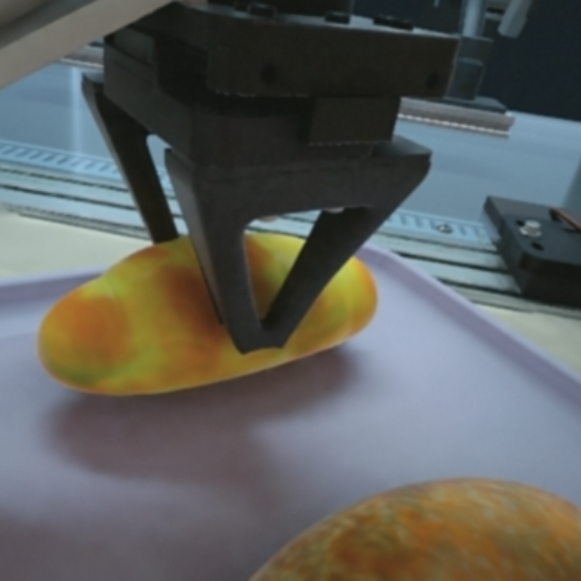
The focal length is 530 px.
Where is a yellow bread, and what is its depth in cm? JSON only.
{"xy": [156, 343], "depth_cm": 15.7}
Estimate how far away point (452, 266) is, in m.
0.334
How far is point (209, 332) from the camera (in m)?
0.163
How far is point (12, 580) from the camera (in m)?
0.128
